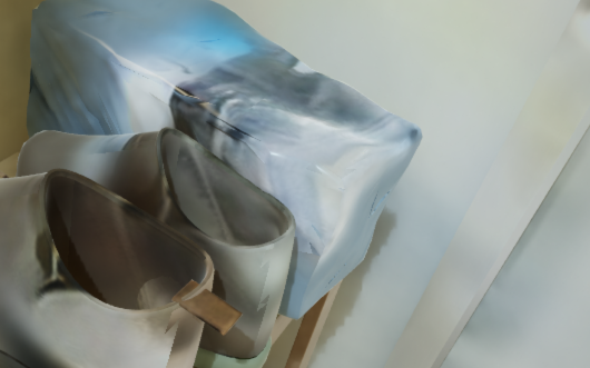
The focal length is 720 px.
Of the shoe seen at 144,295 and the point at 461,16, which sits deeper in the scene? It's the point at 461,16.
Of the point at 523,307 and the point at 154,48, which sits deeper in the scene? It's the point at 523,307.
Of the point at 287,319 and the point at 128,349, which sits deeper in the scene? It's the point at 287,319.
Of the point at 355,137 and the point at 556,123, which sits deeper in the scene? It's the point at 556,123.
Judging from the image, how far is the point at 154,48 from the shoe seen at 144,295, in inches? Around 6.8 inches.
